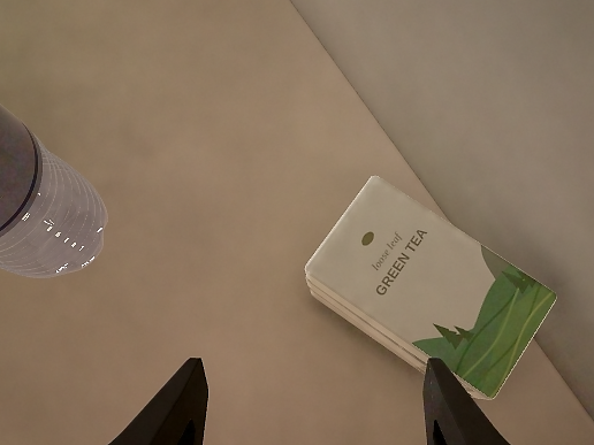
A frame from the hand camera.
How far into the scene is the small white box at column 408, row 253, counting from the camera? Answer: 23.2 centimetres
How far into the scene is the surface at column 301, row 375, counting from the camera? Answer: 29.2 centimetres
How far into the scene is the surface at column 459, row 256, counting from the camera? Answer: 23.0 centimetres
